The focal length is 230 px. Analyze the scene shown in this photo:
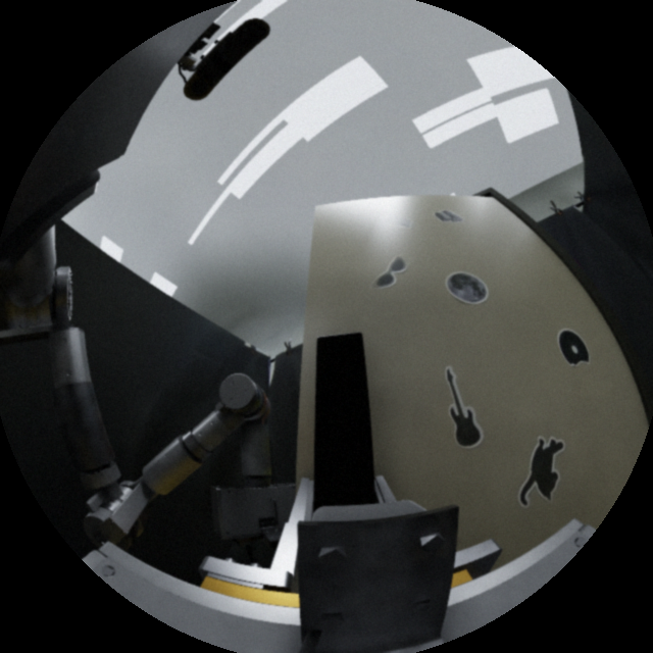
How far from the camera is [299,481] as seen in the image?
12.9 centimetres

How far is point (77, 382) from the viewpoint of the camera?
0.19m

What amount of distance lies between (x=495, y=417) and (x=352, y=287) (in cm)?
17.6

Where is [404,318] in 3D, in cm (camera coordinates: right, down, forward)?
(6.8, -0.7, 19.6)

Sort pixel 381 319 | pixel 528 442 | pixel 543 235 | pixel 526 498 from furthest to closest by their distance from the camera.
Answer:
pixel 543 235, pixel 381 319, pixel 528 442, pixel 526 498

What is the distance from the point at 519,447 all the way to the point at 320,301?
21.5 centimetres

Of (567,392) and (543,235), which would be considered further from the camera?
(543,235)

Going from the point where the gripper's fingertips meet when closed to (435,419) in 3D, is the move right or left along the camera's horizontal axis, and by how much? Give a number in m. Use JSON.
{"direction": "right", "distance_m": 0.065}

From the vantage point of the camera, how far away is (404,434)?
0.14m

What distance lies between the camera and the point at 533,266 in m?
0.20

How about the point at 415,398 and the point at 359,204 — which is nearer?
the point at 415,398

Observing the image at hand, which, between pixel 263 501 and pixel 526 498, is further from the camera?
pixel 263 501

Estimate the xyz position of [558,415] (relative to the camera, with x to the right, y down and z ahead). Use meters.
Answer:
(0.182, 0.070, 0.108)

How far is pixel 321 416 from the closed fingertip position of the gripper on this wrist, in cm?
4.5

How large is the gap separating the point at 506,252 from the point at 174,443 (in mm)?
548

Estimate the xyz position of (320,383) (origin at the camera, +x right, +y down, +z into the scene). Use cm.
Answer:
(-0.3, 3.3, 13.5)

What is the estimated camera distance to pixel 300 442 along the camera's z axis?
0.15m

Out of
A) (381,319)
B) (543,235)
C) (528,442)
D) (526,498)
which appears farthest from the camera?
(543,235)

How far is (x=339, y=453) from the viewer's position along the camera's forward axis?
0.11 meters

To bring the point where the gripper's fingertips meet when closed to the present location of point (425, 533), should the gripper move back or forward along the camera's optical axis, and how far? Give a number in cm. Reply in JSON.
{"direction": "back", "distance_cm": 8.4}

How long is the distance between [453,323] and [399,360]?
62mm

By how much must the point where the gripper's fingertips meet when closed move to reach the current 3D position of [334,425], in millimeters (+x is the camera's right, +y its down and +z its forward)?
(-5, -38, 9)

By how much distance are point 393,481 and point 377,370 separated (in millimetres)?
81

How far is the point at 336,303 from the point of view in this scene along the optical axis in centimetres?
22.2

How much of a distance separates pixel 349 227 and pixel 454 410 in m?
0.27

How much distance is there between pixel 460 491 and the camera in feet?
0.34

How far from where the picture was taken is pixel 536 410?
11.8cm
